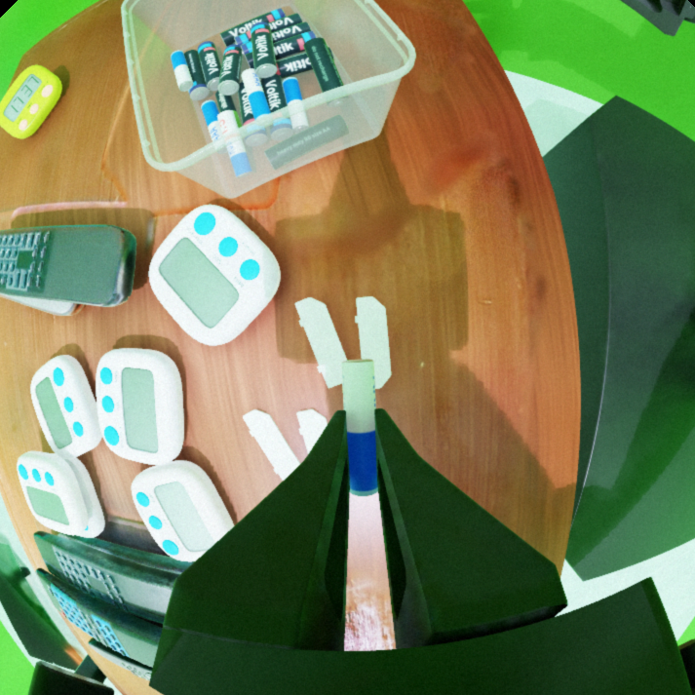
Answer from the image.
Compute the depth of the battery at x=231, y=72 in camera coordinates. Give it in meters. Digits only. 0.157
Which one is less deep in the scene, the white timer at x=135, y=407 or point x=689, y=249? white timer at x=135, y=407
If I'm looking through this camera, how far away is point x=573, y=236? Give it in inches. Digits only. 12.1
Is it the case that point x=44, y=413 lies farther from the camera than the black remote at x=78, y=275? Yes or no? yes
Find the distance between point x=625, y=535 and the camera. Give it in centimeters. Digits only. 26.8
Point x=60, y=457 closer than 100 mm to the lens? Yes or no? no
